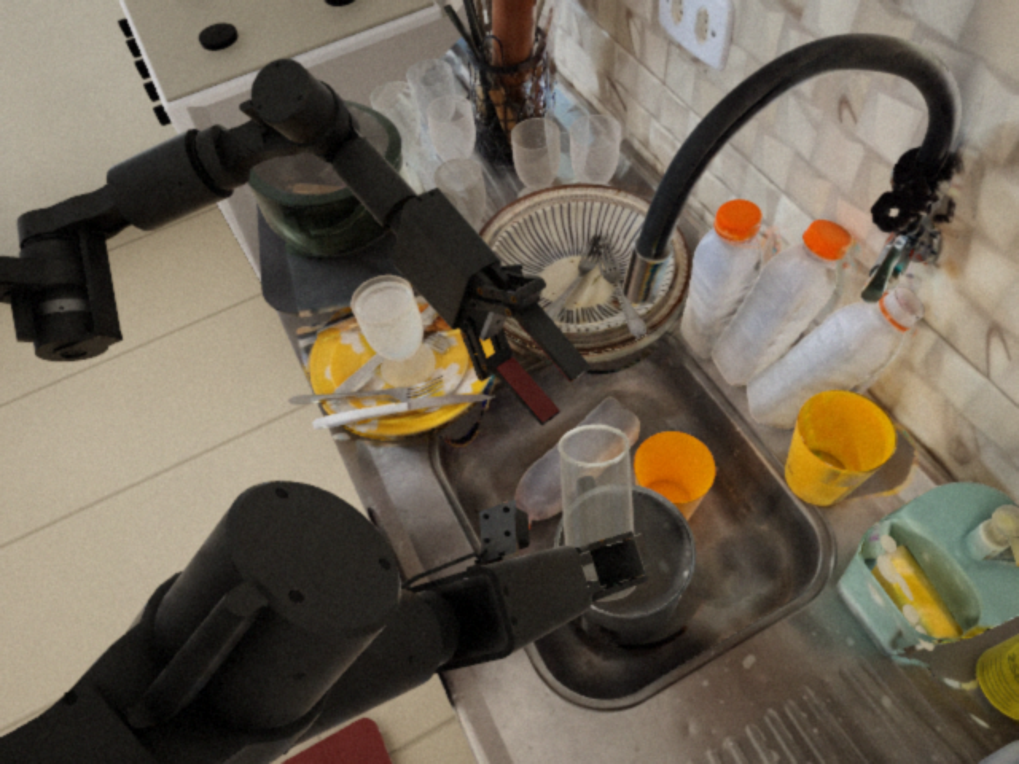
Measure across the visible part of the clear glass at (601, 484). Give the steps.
Real size ≈ 5.5 cm
Opposite edges: (562, 487), (631, 483)
Apparent size = sqrt((631 - 562)^2 + (487 - 483)^2) = 69 px
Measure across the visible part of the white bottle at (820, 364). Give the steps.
Real size ≈ 20.4 cm
Opposite edges: (750, 409), (921, 300)
Apparent size = sqrt((921 - 750)^2 + (409 - 300)^2) = 203 px
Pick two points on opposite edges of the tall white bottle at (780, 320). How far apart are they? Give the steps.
Real size ≈ 7.1 cm
Opposite edges: (747, 294), (799, 335)
Apparent size = sqrt((799 - 747)^2 + (335 - 294)^2) = 66 px
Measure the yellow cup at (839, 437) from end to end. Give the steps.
Real size ≈ 12.7 cm
Opposite edges: (789, 488), (875, 402)
Apparent size = sqrt((875 - 789)^2 + (488 - 402)^2) = 122 px
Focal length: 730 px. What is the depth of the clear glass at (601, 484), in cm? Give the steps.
Distance from the camera = focal length * real size / apparent size = 730 * 5.5 / 69 = 58.2 cm
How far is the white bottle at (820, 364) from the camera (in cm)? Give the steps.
Distance from the camera = focal length * real size / apparent size = 730 * 20.4 / 203 = 73.4 cm
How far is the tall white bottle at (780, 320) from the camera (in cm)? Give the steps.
Distance from the camera = focal length * real size / apparent size = 730 * 7.1 / 66 = 78.5 cm
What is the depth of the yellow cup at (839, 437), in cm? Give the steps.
Distance from the camera = focal length * real size / apparent size = 730 * 12.7 / 122 = 76.0 cm
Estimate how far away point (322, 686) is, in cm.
22.0
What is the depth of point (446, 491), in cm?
83.4
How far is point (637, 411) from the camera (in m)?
1.01
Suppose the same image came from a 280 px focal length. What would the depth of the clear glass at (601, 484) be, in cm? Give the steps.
Distance from the camera = focal length * real size / apparent size = 280 * 5.5 / 69 = 22.3 cm
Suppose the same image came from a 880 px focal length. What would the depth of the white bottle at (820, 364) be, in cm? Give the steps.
Distance from the camera = focal length * real size / apparent size = 880 * 20.4 / 203 = 88.4 cm
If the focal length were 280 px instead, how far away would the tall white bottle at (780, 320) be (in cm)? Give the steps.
Distance from the camera = focal length * real size / apparent size = 280 * 7.1 / 66 = 30.1 cm
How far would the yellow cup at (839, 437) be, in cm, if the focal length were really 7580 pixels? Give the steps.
Distance from the camera = focal length * real size / apparent size = 7580 * 12.7 / 122 = 789.1 cm
